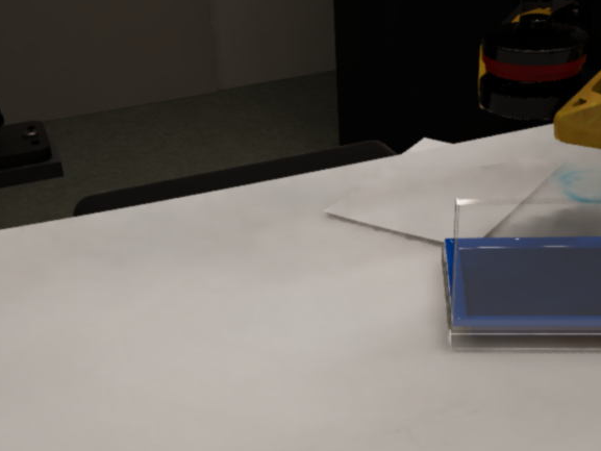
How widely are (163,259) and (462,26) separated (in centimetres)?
193.6

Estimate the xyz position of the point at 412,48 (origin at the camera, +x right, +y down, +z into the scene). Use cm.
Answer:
(27.9, -43.9, 233.9)

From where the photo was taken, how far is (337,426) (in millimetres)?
409

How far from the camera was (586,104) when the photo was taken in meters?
0.462

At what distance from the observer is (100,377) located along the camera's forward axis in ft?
1.474

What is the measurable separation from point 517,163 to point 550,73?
0.194 meters

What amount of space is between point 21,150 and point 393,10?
171.0 centimetres

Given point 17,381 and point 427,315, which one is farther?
point 427,315

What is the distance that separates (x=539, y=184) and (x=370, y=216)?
0.386ft

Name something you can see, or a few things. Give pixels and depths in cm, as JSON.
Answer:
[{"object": "black stamp", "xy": [564, 44], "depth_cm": 46.0}, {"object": "white paper sheet", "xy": [428, 218], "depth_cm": 57.9}]

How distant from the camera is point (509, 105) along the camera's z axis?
0.472 meters

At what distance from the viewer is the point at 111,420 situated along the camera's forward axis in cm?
42.0

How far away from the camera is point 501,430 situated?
0.401 metres

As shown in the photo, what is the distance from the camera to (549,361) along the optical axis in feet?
1.454

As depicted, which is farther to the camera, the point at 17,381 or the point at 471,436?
the point at 17,381

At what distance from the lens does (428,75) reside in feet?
7.819

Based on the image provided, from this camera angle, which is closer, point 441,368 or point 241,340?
point 441,368

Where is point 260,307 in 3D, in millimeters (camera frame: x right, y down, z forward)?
(-21, 44, 500)
